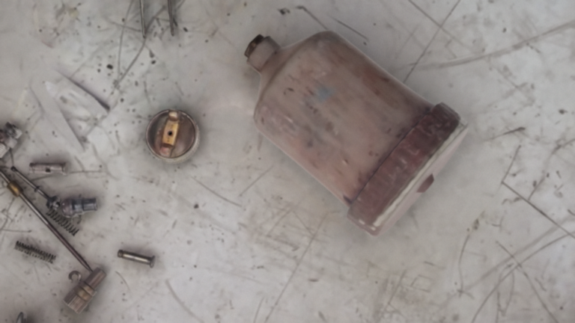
real distance the knurled knob at (72, 298) to the dark valve plug at (72, 207) (mm) = 61
viewer distance to the dark valve plug at (72, 207) (mm) = 802
measured distance the long fluid needle at (15, 189) to point (228, 119) (mm) = 153
depth to the long fluid needle at (15, 189) (mm) = 809
the knurled knob at (72, 298) range from camera (mm) = 794
range point (93, 167) to point (207, 132) (mm) = 82
